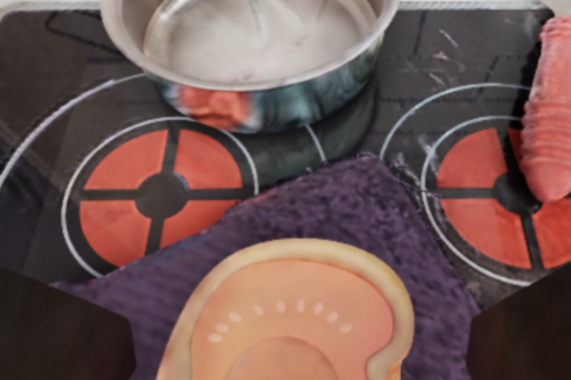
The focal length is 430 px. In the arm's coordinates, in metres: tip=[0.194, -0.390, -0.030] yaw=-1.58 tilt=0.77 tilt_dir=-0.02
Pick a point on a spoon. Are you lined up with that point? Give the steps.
Spoon: at (566, 81)
Spot straight below the gripper: (305, 353)
Offset right in the image ≈ 0.083 m
Offset up in the image ≈ 0.085 m
Image right, in the arm's axes = (cos(yaw), sin(yaw)) = (cos(-1.58), sin(-1.58)) = (-0.009, -1.000)
Image up, in the arm's axes = (-sin(yaw), cos(yaw)) = (1.000, -0.009)
Move = offset right * image right + offset up * image up = 0.083 * (-0.009, -1.000) + 0.085 * (1.000, -0.009) = (0.084, -0.084) m
Target = tip + move = (0.194, -0.390) + (0.084, -0.084) = (0.278, -0.474) m
Length of the move = sqrt(0.084^2 + (-0.084)^2) = 0.119 m
Lined up (within 0.02 m)? 0.119 >= 0.02, so no
